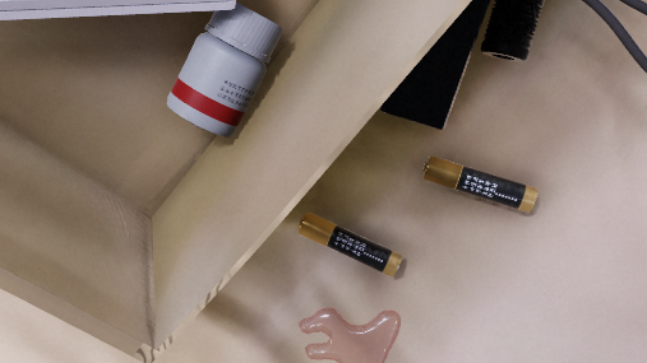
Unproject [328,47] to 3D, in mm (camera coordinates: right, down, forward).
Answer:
(2, -48, 244)

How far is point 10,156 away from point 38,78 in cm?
3.5

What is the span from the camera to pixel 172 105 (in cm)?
25.6

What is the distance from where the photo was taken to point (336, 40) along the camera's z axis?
24.2cm

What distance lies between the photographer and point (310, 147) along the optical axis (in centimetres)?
21.1

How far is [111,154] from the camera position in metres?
0.283

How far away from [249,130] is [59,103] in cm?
8.1

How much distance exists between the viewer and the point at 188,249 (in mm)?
239

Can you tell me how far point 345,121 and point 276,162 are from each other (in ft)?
0.110

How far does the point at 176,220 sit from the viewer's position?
26.7 centimetres

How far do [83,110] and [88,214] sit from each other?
47mm

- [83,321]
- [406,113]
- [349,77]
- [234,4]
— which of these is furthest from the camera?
[406,113]

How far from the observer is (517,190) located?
0.272 m

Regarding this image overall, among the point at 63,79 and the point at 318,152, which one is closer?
the point at 318,152

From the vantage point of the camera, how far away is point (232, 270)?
0.204 meters

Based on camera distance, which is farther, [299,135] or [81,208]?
[81,208]

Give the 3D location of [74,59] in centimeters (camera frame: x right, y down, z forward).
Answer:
(-9.9, -4.9, 26.5)
